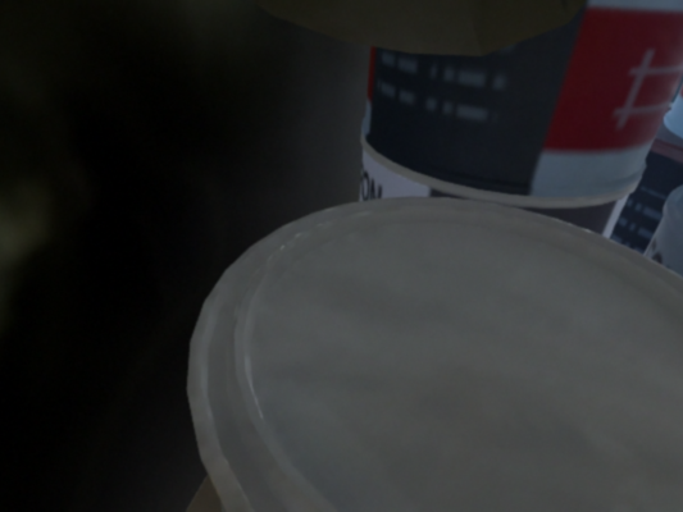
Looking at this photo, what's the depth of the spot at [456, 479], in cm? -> approximately 5.6 cm
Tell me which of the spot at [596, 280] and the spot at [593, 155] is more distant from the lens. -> the spot at [593, 155]
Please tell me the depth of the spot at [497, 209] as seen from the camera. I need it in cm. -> approximately 11.6 cm
